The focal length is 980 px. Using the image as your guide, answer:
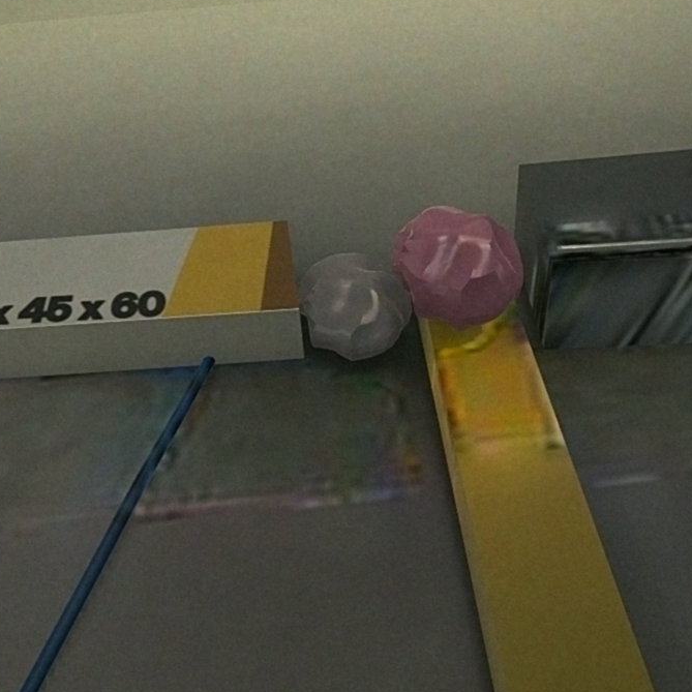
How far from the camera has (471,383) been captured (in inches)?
16.26

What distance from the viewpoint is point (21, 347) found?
463mm

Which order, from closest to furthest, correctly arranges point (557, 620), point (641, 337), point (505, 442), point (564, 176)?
point (557, 620) < point (505, 442) < point (641, 337) < point (564, 176)

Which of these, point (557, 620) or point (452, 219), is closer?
point (557, 620)

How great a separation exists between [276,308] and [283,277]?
0.080 feet

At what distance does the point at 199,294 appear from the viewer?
0.468 metres

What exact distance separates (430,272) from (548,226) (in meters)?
0.076

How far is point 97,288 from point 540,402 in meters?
0.218

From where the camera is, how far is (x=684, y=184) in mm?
483

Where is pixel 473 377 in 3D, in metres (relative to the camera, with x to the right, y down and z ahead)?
(0.054, 0.013, 0.416)

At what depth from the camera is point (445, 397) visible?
40.7 cm

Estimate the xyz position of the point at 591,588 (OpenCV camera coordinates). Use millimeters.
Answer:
(83, 82, 330)

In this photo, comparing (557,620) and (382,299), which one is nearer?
(557,620)

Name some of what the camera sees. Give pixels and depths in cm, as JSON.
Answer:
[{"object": "yellow bar", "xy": [563, 572], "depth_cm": 33.6}, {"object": "dark grey container", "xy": [588, 287], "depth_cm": 44.6}, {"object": "pink crumpled ball", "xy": [438, 243], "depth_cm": 42.7}, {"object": "grey crumpled ball", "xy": [353, 321], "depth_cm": 45.7}]

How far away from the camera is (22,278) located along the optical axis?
485 millimetres

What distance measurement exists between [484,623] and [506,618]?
22mm

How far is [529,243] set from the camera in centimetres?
49.2

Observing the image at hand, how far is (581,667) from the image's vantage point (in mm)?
308
